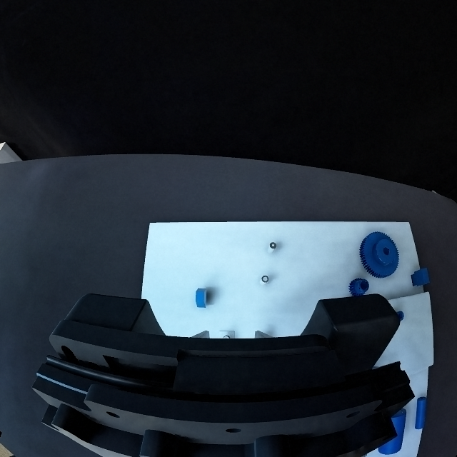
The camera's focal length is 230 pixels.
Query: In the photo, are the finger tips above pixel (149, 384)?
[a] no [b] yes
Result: b
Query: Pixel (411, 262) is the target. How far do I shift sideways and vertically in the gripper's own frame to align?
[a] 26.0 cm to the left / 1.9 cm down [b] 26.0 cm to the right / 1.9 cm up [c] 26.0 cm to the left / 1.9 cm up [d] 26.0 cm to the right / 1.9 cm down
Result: d
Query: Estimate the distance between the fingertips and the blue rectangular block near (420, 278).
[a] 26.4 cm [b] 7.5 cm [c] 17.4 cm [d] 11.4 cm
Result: a
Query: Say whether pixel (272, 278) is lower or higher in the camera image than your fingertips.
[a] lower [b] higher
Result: b
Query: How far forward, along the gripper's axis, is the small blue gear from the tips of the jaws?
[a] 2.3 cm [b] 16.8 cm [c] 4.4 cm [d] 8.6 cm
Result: d
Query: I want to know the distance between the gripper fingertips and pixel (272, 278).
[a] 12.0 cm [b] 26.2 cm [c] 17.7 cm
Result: a
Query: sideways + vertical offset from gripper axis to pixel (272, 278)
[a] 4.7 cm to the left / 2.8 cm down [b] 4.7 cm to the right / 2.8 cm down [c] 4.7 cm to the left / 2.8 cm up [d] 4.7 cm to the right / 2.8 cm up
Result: b
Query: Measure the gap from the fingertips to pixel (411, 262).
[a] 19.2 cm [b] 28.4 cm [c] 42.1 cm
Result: b
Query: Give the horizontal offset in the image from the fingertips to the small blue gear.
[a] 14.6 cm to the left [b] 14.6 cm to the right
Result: b
